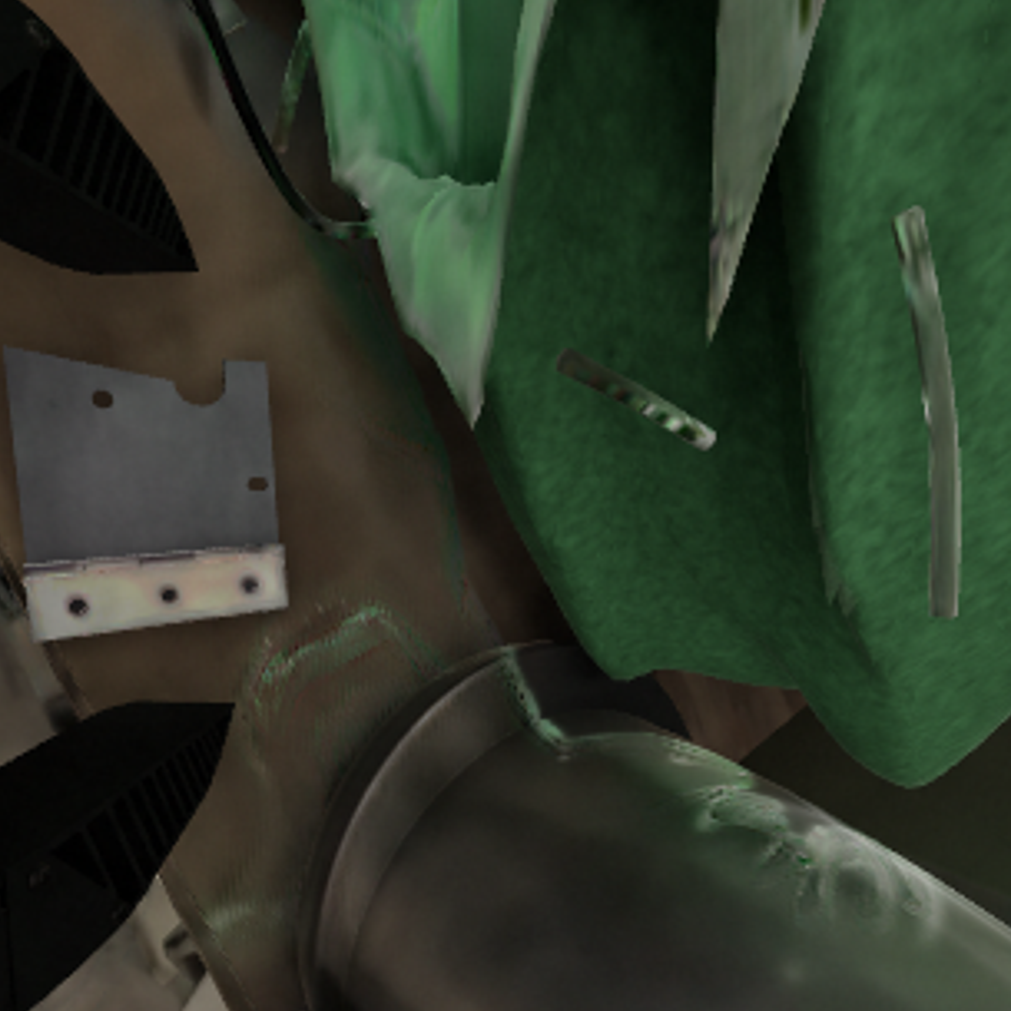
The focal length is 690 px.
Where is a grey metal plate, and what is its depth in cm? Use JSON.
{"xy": [67, 462], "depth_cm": 16.5}
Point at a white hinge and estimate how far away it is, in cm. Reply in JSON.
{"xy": [120, 608], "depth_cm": 17.0}
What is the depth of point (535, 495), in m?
0.15
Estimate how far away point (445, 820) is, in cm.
18.8
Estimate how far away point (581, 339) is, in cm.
12.9
